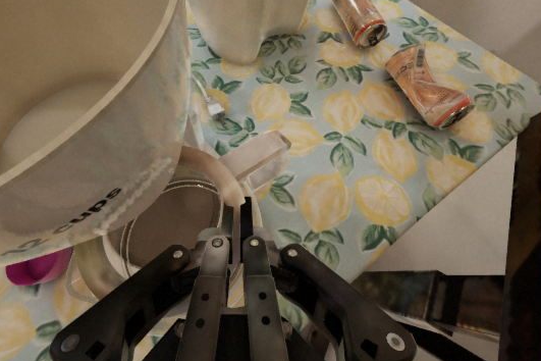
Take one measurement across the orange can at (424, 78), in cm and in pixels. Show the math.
Real span ≈ 14.2 cm
Edge pixels: (402, 48), (457, 121)
Apparent span = √((457 − 402)² + (121 − 48)²) = 91 px
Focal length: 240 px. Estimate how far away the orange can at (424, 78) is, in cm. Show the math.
Distance = focal length × real span ÷ apparent span = 240 × 14.2 ÷ 91 = 37.5 cm
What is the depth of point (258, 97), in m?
0.431
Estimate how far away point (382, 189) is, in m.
0.358
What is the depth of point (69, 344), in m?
0.083
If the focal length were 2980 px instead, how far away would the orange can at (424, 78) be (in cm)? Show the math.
Distance = focal length × real span ÷ apparent span = 2980 × 14.2 ÷ 91 = 465.0 cm
